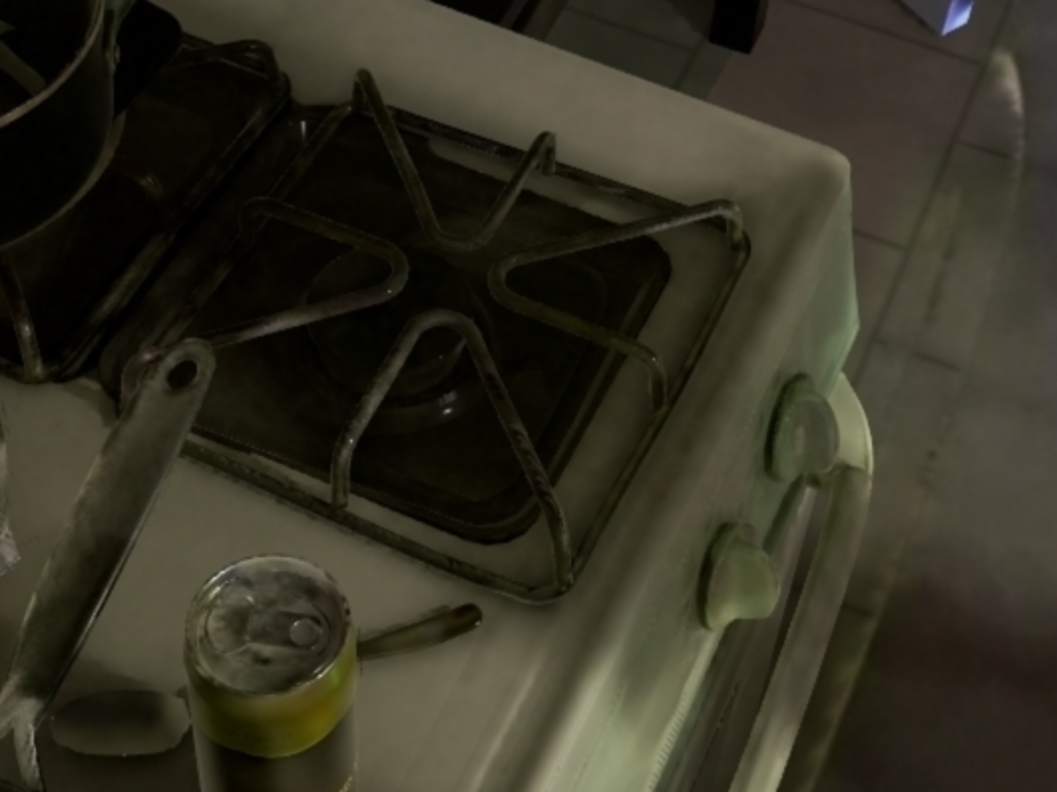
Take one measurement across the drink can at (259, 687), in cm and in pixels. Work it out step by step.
True size ~ 5.5 cm
Opposite edges: (187, 689), (355, 685)
Apparent size = sqrt((355 - 187)**2 + (689 - 685)**2) = 168 px
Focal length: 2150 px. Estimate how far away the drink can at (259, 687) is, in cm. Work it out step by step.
Depth = focal length * true size / apparent size = 2150 * 5.5 / 168 = 70.4 cm
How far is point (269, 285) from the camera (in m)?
1.007
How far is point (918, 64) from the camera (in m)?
2.439
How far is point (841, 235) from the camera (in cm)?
106.7
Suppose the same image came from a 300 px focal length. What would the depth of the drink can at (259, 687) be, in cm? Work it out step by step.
Depth = focal length * true size / apparent size = 300 * 5.5 / 168 = 9.8 cm
